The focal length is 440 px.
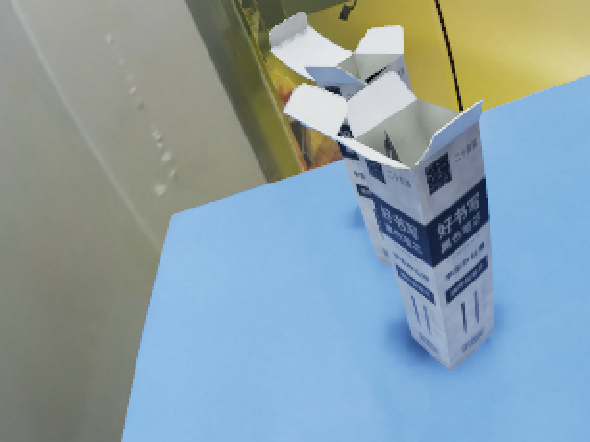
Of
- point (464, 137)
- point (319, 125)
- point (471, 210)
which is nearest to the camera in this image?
point (319, 125)

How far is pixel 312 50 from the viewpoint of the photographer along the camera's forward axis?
0.999ft

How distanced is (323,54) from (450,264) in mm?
176

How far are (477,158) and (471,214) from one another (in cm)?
3.1

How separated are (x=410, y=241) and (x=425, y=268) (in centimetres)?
1.8

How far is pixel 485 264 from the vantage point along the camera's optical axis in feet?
0.80

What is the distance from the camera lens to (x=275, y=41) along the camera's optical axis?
0.30m

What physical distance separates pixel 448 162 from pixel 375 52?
136 millimetres

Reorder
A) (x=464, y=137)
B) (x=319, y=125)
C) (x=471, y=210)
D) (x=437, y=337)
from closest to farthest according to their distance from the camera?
(x=319, y=125) < (x=464, y=137) < (x=471, y=210) < (x=437, y=337)

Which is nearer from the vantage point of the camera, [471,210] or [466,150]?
[466,150]

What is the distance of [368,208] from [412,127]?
4.96 inches

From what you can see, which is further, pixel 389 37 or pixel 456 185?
pixel 389 37

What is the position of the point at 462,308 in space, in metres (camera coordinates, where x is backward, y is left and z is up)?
(-0.253, -0.101, -0.056)

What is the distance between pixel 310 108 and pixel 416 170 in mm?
52

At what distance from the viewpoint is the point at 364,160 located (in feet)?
0.71

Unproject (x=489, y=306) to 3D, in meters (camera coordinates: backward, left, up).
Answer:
(-0.272, -0.128, -0.061)

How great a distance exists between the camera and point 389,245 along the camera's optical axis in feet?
0.83

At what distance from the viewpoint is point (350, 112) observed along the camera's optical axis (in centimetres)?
21.2

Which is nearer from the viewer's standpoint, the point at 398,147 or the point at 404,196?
the point at 404,196

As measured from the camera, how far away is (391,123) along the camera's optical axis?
0.22 metres

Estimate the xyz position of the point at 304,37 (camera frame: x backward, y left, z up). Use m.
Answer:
(-0.308, -0.007, 0.136)

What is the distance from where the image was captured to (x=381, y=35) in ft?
0.93

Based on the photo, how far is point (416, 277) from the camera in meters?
0.24
